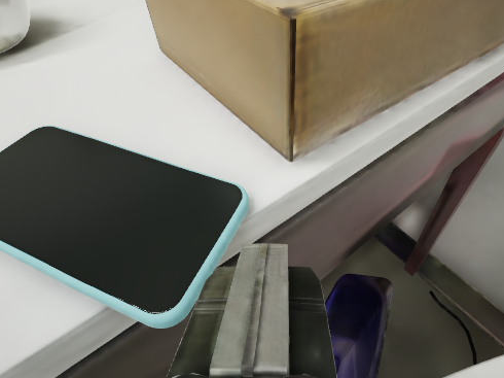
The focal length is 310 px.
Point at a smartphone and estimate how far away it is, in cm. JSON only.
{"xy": [78, 232], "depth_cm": 13.2}
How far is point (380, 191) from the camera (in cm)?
26.4
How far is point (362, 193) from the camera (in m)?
0.239
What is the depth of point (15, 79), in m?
0.239
